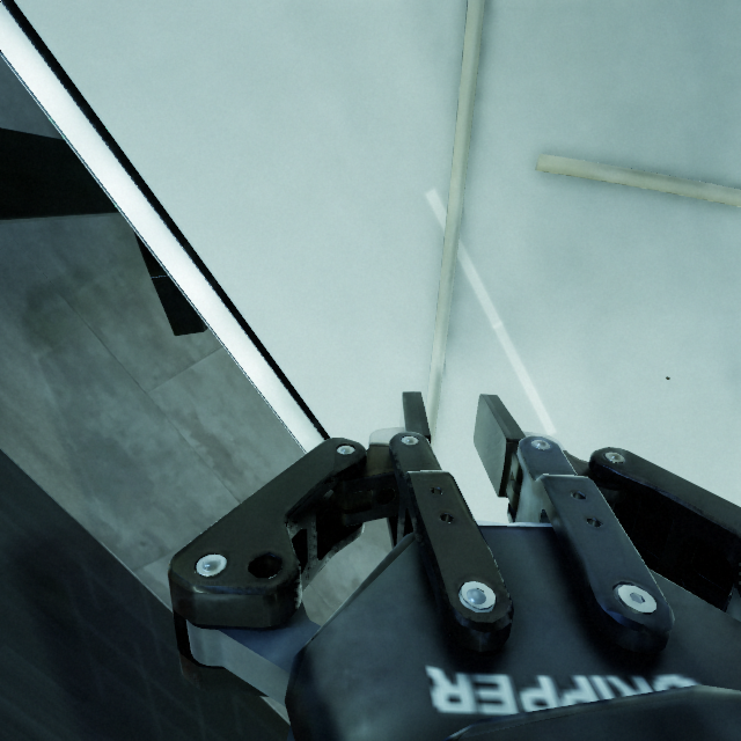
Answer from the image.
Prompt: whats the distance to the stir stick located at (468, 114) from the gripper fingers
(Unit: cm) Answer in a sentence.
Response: Distance from the claw tips to the stir stick located at (468, 114) is estimated at 12.2 centimetres.

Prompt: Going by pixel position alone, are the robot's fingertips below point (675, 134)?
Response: Yes.

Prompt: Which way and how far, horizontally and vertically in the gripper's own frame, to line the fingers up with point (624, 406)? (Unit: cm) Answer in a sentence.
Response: Move the gripper 10.2 centimetres to the right and 2.0 centimetres down.

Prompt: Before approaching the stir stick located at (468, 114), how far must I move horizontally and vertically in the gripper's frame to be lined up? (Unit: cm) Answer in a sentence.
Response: It's 1.0 centimetres to the right and 11.2 centimetres up in the gripper's frame.

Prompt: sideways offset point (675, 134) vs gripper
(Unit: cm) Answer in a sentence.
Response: With respect to the gripper tips, the lateral displacement of point (675, 134) is 9.7 centimetres to the right.

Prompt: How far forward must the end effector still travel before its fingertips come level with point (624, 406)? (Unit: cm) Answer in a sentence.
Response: To be level with point (624, 406), the gripper must still advance 5.2 centimetres.

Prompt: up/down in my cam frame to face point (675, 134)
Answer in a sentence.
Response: To be aimed dead at point (675, 134), I should move in my camera view up.

